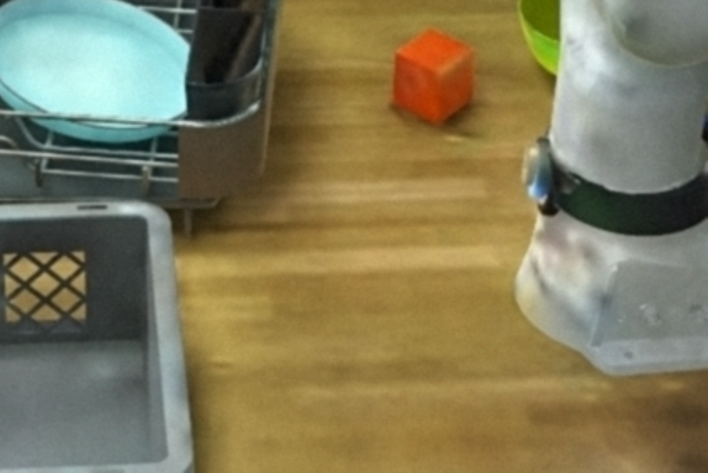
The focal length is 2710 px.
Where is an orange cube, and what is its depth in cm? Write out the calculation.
Position in the image: (419, 90)
Edges: (416, 114), (450, 39)
Size in pixels = sqrt((450 - 416)^2 + (114 - 39)^2) = 82 px
Physical size: about 6.9 cm
Distance = focal length * physical size / size in pixels = 2710 * 6.9 / 82 = 228.0 cm
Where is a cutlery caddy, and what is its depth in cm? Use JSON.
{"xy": [214, 66], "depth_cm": 216.6}
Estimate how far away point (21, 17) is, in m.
2.233
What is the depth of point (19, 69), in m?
2.180
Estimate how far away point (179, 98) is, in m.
2.205
